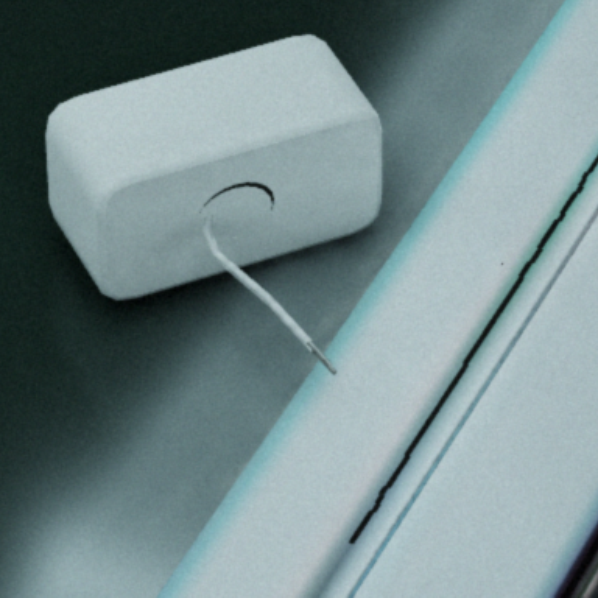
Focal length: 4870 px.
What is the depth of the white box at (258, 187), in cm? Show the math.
Physical span ≈ 4.4 cm
Edge pixels: (47, 131), (375, 218)
Span in pixels = √((375 − 47)² + (218 − 131)²) = 339 px
Distance = focal length × physical span / span in pixels = 4870 × 4.4 / 339 = 63.2 cm
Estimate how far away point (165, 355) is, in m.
0.602
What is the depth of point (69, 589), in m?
0.570
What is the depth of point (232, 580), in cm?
56.9
